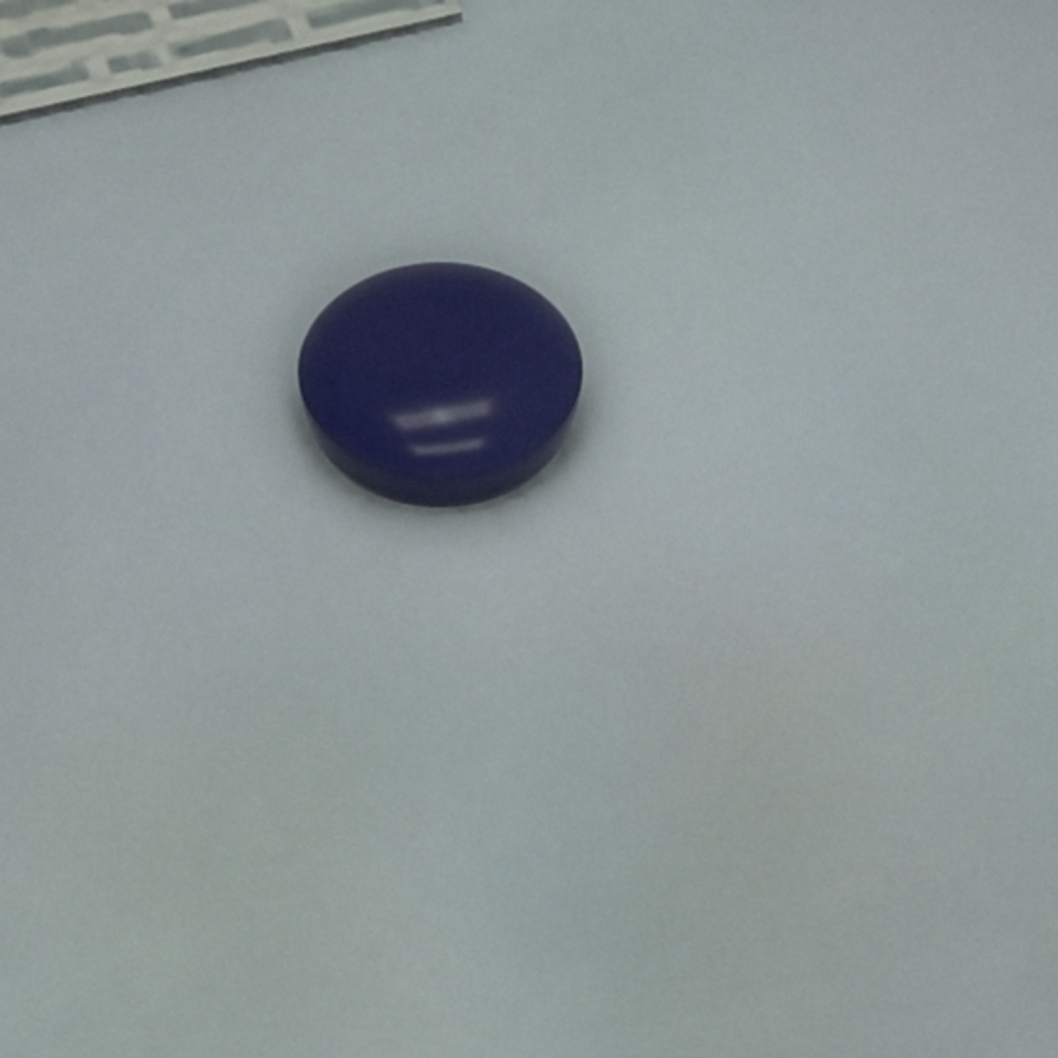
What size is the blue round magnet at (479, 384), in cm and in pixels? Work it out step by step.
Real size ≈ 3.0 cm
Edges: (298, 384), (582, 384)
Size in the image = 582 − 298 = 284 px
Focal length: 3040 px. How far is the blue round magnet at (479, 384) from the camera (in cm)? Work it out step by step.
Distance = focal length × real size ÷ size in the image = 3040 × 3.0 ÷ 284 = 32.1 cm
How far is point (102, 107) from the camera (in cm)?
35.5
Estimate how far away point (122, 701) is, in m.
0.302
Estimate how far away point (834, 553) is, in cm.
31.4
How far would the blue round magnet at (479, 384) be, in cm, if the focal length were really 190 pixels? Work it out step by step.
Distance = focal length × real size ÷ size in the image = 190 × 3.0 ÷ 284 = 2.0 cm
